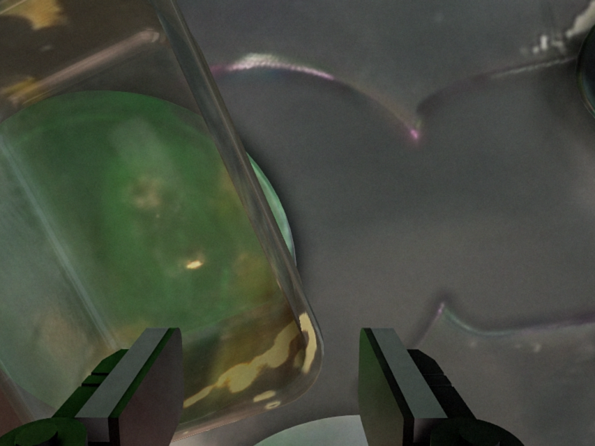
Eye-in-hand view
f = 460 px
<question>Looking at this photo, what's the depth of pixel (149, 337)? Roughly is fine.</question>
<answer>I'd say 0.09 metres.</answer>
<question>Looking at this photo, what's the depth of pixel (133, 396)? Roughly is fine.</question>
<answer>I'd say 0.07 metres.</answer>
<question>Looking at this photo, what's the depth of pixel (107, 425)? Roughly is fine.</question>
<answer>I'd say 0.07 metres.</answer>
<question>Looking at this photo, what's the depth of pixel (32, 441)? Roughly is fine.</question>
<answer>I'd say 0.06 metres.</answer>
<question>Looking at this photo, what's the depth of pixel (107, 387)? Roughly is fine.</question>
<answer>I'd say 0.08 metres.</answer>
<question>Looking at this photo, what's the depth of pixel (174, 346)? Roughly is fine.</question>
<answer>I'd say 0.10 metres.</answer>
